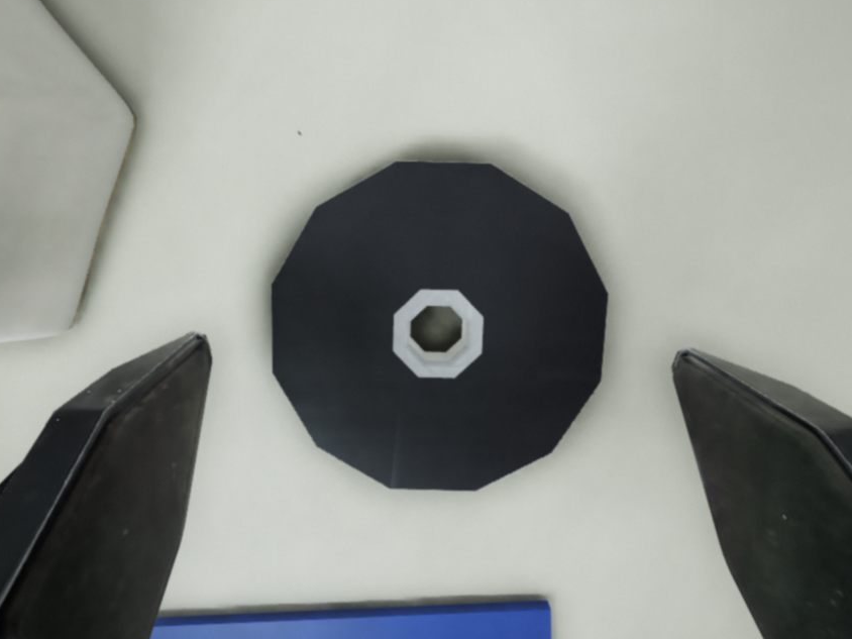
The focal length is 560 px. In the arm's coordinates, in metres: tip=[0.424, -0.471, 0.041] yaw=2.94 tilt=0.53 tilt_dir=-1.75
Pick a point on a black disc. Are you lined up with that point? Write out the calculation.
Black disc: at (558, 296)
Going straight down, the gripper lands at: (432, 342)
Gap right in the picture ~ 0.022 m
Gap up in the picture ~ 0.011 m
Picture right, in the arm's axes = (cos(yaw), sin(yaw)) = (cos(2.94), sin(2.94)) = (-0.980, 0.200)
Picture up, in the arm's axes = (-sin(yaw), cos(yaw)) = (-0.200, -0.980)
Move = gap right * picture right + gap up * picture up = 0.022 * (-0.980, 0.200) + 0.011 * (-0.200, -0.980) = (-0.024, -0.006) m
New position = tip + move = (0.424, -0.471) + (-0.024, -0.006) = (0.400, -0.477) m
Distance to move = sqrt((-0.024)**2 + (-0.006)**2) = 0.025 m
Lined up (within 0.02 m)? 0.025 >= 0.02, so no
